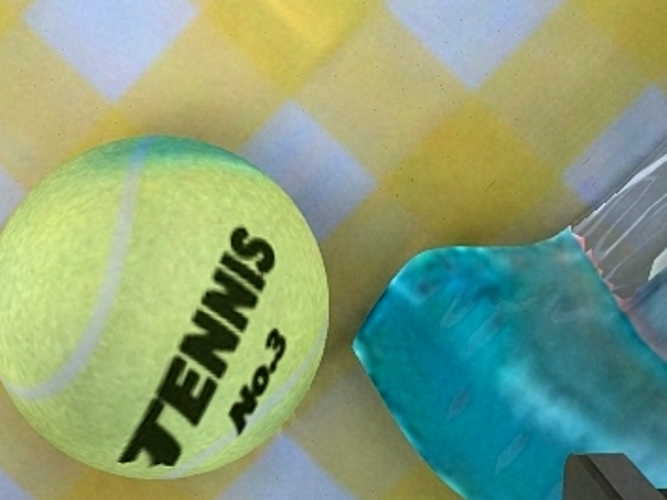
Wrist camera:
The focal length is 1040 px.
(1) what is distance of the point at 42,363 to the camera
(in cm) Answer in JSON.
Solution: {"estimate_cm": 17}
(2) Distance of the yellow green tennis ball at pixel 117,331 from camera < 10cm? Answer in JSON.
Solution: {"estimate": false}
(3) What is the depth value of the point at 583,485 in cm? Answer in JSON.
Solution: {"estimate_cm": 14}
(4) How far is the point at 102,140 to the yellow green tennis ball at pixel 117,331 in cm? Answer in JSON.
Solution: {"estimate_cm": 7}
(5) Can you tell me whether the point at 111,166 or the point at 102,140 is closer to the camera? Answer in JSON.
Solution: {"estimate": "point at 111,166"}
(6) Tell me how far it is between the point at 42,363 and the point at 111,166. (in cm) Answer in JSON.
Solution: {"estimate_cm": 4}
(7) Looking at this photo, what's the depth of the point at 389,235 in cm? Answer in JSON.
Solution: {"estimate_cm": 24}
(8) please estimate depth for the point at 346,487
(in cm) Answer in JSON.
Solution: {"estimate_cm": 25}
